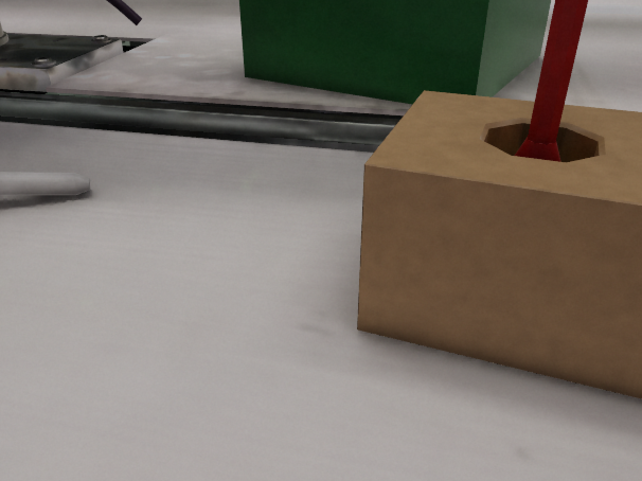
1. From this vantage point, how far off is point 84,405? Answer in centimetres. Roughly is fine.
I'd estimate 12 centimetres.
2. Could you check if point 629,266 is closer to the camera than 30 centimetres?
yep
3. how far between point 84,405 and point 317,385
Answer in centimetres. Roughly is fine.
I'd say 5 centimetres.
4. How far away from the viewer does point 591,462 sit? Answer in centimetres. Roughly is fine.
It's about 11 centimetres away.
